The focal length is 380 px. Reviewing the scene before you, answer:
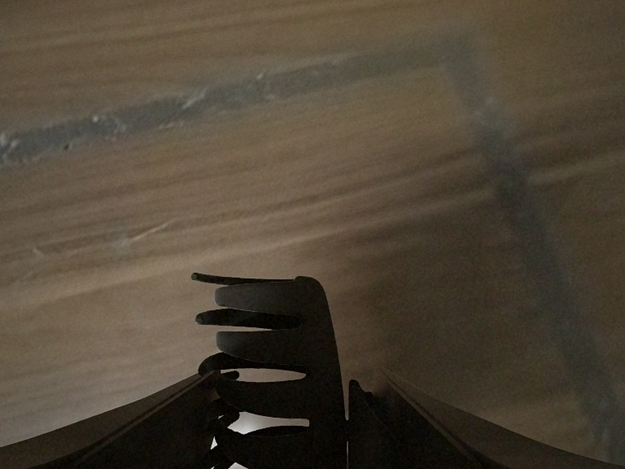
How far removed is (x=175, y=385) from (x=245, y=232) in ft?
0.377

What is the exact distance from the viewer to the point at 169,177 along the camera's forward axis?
20.5 cm

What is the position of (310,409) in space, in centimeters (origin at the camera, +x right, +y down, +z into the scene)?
(-0.1, 4.3, 9.2)

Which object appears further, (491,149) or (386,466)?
(491,149)

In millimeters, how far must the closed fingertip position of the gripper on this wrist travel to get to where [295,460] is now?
30

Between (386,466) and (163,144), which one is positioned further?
(163,144)

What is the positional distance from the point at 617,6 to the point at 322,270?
0.247m

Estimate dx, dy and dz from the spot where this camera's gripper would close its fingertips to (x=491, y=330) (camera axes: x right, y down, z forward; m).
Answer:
(0.094, 0.003, 0.070)

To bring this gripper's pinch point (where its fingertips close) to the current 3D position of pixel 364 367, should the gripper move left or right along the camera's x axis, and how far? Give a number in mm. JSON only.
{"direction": "right", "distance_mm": 31}

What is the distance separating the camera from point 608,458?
0.174 metres

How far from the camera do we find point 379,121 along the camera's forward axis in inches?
8.41

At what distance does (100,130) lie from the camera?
0.692 ft

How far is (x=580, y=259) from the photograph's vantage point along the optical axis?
0.196 meters

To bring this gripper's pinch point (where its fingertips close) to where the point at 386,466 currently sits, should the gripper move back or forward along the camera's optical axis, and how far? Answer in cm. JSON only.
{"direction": "back", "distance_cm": 3.7}

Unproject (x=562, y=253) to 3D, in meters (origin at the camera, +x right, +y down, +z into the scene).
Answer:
(0.130, 0.010, 0.196)

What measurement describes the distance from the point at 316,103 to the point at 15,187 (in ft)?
0.558

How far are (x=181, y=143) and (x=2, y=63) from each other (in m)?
0.121

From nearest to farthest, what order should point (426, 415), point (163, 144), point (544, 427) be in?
1. point (426, 415)
2. point (544, 427)
3. point (163, 144)

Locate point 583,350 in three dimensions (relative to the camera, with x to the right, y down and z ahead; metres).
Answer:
(0.133, 0.057, 0.185)

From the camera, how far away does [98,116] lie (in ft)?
0.699

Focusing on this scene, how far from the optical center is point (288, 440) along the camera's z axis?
3.50 inches

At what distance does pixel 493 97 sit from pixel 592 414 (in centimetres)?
17.1

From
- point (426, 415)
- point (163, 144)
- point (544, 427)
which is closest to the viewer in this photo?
point (426, 415)

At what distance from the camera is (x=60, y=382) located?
0.180 meters

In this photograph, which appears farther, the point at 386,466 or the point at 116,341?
the point at 116,341

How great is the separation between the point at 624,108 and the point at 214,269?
248 millimetres

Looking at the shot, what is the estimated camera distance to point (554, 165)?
0.208 meters
